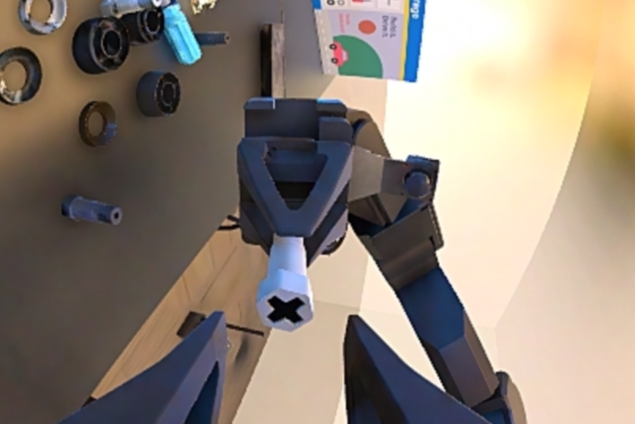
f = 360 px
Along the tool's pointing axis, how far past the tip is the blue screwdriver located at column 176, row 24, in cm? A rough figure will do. Roughly 28 centimetres.
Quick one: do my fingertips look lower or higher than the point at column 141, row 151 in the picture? The fingertips are lower in the picture.
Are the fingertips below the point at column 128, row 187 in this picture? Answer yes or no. Yes.
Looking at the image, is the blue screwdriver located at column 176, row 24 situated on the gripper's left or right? The blue screwdriver located at column 176, row 24? left.
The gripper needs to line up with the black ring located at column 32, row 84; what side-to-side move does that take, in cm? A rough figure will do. 17 centimetres left to line up with the black ring located at column 32, row 84.
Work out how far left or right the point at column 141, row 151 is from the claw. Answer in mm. About 146 millimetres left.
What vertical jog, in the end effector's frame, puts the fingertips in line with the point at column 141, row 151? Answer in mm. The gripper's vertical error to the point at column 141, row 151, expressed in its own frame, is 18 millimetres down.
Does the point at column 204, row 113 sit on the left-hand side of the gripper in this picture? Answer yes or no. Yes.
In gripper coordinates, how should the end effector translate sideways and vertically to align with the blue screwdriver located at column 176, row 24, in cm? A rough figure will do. In the gripper's own frame, pointing the fingers straight at the blue screwdriver located at column 176, row 24 calls for a shift of 11 centimetres left and 10 centimetres up.
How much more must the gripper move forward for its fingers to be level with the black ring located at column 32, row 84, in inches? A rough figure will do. Around 5 inches forward.
